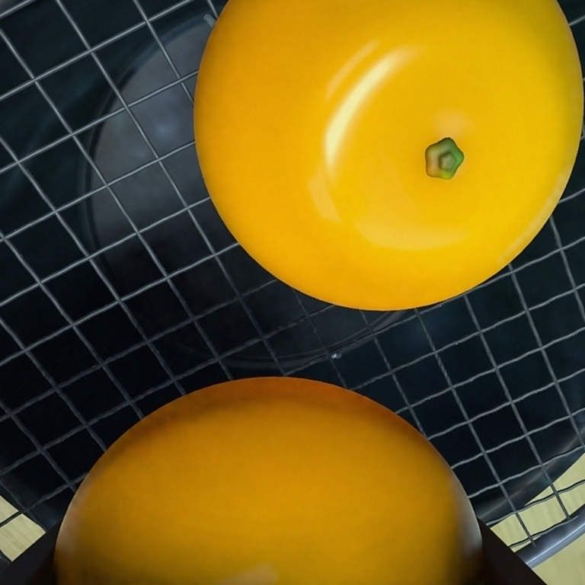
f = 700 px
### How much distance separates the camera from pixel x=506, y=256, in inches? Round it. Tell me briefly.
In camera coordinates, pixel x=506, y=256 has a depth of 5 in.

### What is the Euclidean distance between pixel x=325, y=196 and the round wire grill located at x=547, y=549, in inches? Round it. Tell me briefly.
The 3D distance between pixel x=325, y=196 and the round wire grill located at x=547, y=549 comes to 7 in.

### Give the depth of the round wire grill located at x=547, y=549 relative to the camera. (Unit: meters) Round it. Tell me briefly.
The distance between the lens and the round wire grill located at x=547, y=549 is 0.24 m.

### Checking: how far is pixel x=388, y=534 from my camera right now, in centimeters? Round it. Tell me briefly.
Relative to the camera, pixel x=388, y=534 sits at a depth of 10 cm.

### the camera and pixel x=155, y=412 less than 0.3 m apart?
yes

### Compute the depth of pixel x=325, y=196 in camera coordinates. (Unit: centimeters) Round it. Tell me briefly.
The range from the camera to pixel x=325, y=196 is 11 cm.

